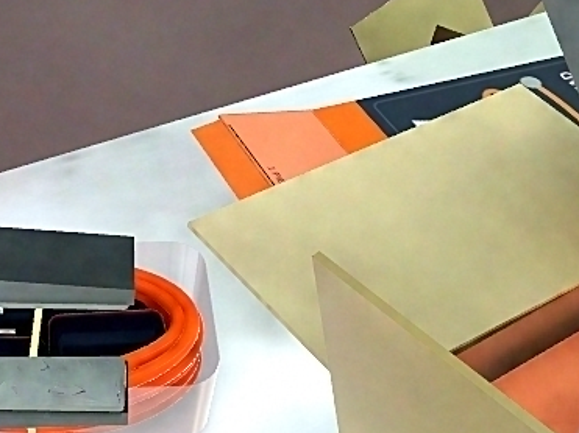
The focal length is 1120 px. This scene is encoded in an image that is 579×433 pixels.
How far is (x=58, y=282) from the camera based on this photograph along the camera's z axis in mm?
220

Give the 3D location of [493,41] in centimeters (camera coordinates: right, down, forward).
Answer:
(12.4, -10.8, 73.9)

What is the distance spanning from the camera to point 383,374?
0.19m

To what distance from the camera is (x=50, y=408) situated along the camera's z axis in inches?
9.69

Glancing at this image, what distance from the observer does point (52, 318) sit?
18.38 inches

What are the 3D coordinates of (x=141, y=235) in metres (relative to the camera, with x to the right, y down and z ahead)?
(-0.075, 0.010, 0.563)

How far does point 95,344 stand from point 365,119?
0.618ft

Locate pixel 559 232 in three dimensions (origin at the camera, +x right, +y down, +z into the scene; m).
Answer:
(0.061, 0.004, 0.274)

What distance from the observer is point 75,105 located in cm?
209.5

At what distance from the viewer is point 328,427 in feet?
1.57

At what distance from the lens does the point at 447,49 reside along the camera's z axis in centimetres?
72.7

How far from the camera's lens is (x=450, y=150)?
28.8 cm

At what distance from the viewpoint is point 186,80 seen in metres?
2.19
